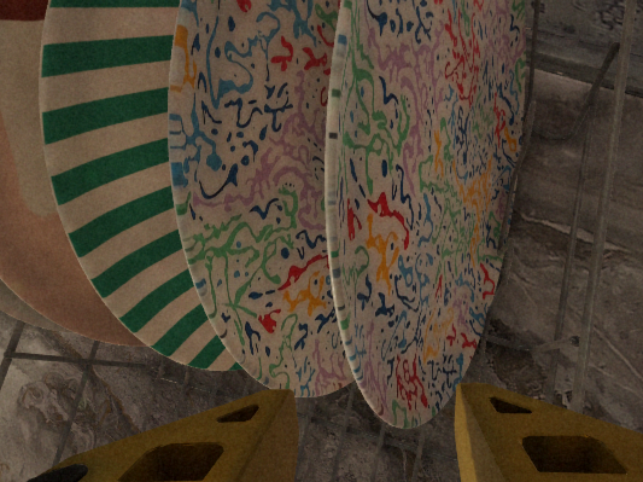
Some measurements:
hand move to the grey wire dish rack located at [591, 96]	Right 0.122 m, up 0.015 m, forward 0.224 m.
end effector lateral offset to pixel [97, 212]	Left 0.101 m.
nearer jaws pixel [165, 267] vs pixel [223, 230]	Pixel [223, 230].
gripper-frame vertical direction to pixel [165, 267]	Down.
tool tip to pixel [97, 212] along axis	0.093 m.
